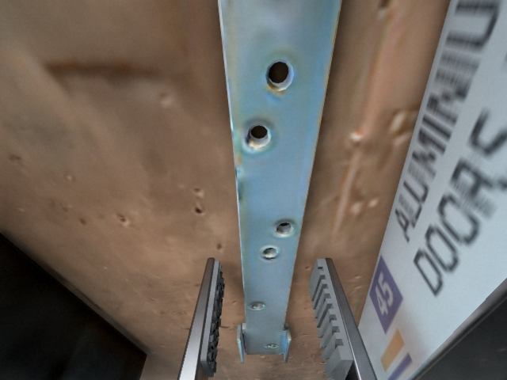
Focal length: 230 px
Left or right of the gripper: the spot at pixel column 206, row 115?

Left, as far as I can tell.

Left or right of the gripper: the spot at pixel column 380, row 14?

Right, as far as I can tell.

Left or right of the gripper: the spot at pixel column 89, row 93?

Left, as far as I can tell.

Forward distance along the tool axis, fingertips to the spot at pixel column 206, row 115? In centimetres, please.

Around 0.7 cm forward.

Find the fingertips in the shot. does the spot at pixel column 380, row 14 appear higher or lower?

In the shot, the spot at pixel column 380, row 14 appears higher than the fingertips.

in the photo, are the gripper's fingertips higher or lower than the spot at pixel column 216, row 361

In the photo, the gripper's fingertips appear higher than the spot at pixel column 216, row 361.

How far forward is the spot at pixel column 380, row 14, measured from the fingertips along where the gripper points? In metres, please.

Something like 0.007 m.

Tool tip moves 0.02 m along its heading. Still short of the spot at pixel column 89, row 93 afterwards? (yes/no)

No.

